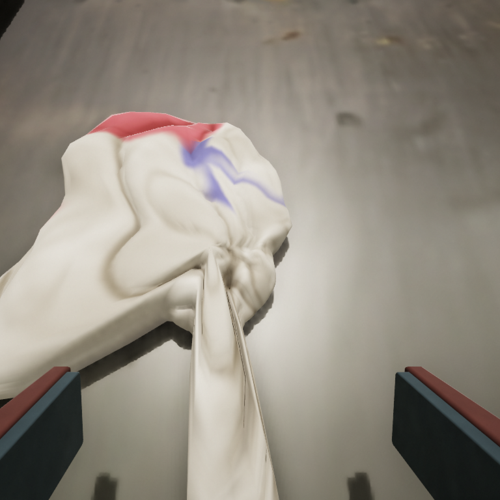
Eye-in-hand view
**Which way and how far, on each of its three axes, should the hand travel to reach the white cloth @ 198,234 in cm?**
Left 1.3 centimeters, then up 4.1 centimeters, then forward 3.9 centimeters

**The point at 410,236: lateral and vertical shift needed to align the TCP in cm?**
Right 9.2 centimeters, then up 3.8 centimeters

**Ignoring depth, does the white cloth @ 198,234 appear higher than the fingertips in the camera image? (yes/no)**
Yes

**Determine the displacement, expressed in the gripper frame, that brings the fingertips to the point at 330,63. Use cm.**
Right 7.5 centimeters, then up 15.9 centimeters, then forward 15.9 centimeters

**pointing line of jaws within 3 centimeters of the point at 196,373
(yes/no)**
Yes

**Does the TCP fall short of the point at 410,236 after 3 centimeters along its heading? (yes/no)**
Yes

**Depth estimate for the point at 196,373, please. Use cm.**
Around 11.0 centimeters

